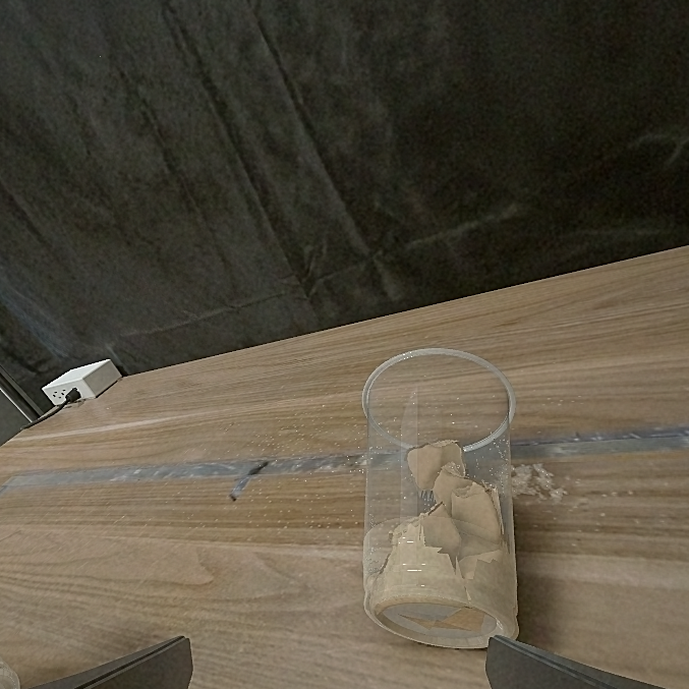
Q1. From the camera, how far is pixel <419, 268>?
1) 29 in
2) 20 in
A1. 2

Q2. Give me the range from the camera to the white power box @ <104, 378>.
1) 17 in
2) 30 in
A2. 2

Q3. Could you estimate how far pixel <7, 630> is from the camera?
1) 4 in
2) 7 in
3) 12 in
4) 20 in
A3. 3

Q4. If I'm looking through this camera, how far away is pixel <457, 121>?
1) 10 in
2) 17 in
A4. 2

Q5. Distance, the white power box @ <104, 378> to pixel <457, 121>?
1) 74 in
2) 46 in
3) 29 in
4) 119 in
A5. 3

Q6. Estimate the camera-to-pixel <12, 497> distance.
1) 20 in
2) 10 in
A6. 1

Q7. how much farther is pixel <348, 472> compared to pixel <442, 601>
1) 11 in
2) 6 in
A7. 2

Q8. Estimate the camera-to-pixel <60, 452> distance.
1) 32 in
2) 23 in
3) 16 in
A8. 2

